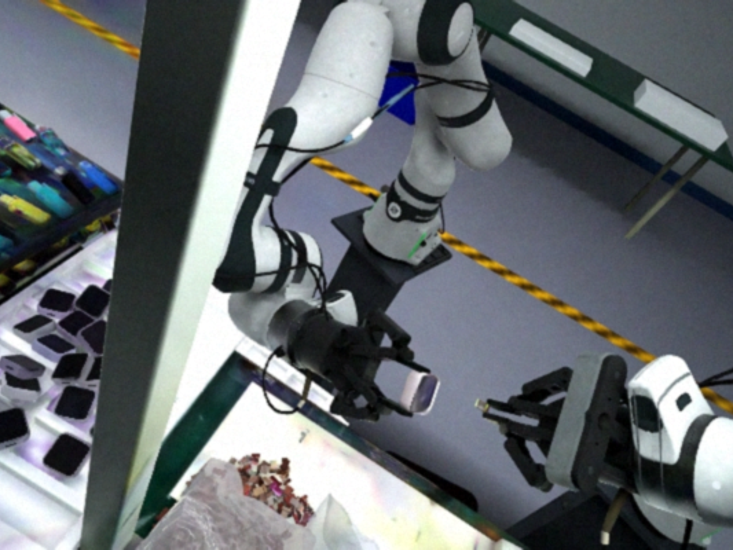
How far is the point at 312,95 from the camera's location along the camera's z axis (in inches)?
26.81

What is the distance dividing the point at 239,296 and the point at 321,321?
169 millimetres

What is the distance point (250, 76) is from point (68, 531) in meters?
0.650

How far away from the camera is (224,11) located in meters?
0.190

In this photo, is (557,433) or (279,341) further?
(279,341)

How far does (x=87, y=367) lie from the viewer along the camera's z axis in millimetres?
728

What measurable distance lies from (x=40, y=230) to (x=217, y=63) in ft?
2.590

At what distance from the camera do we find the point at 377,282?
51.66 inches

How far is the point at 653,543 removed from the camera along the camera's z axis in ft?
3.238

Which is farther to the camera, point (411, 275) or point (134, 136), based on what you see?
point (411, 275)

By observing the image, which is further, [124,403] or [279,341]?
[279,341]

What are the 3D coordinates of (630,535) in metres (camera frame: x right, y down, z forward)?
(0.523, 0.518, 1.073)

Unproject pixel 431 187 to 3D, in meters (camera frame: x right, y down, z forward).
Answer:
(0.134, -0.183, 1.109)

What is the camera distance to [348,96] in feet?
2.232

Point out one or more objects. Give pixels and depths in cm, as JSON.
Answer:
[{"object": "upright post", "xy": [187, 162], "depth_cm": 23.5}]

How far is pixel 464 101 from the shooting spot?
0.938 m

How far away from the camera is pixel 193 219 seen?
0.254m

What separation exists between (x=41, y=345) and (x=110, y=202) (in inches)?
11.58
